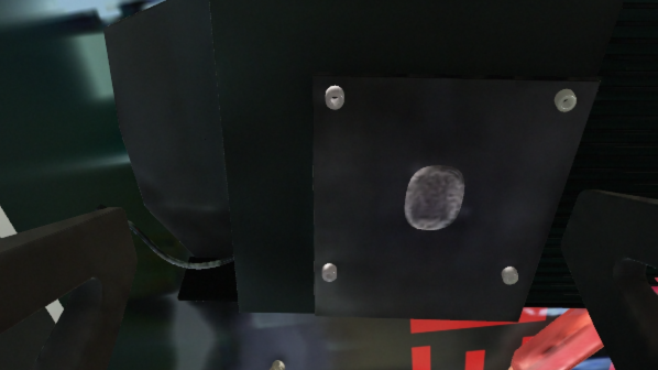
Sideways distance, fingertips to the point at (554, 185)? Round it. right 4 cm
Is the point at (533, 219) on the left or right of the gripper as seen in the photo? right
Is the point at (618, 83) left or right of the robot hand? right
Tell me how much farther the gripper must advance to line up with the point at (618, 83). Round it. 2 cm
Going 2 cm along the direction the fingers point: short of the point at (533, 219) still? no
